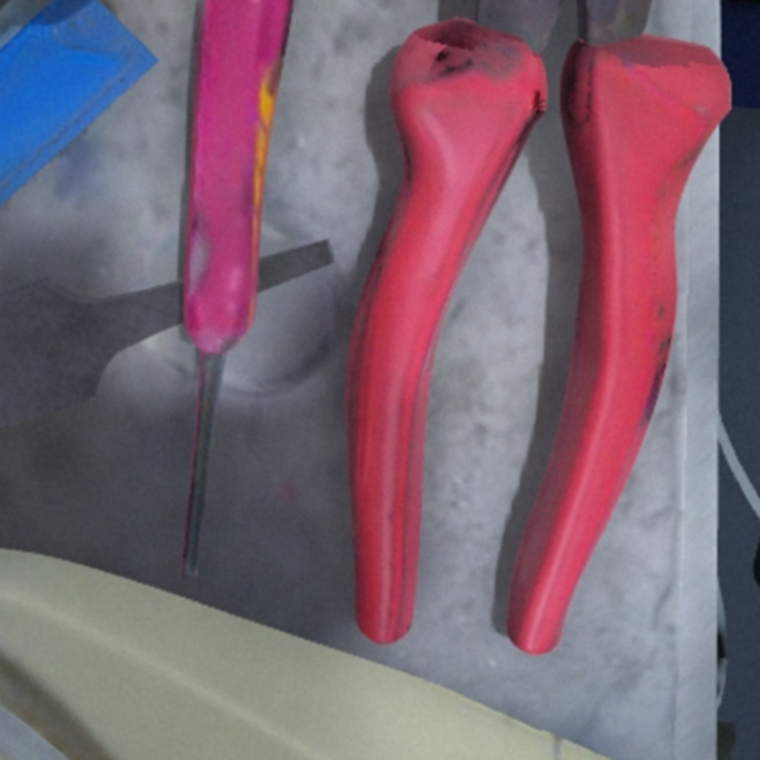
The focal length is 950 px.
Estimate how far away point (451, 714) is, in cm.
24.3
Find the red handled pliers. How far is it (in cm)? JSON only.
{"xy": [659, 106], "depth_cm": 16.4}
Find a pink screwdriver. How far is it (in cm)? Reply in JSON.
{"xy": [223, 90], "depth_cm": 18.0}
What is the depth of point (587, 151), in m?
0.175
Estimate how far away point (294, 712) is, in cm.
22.7
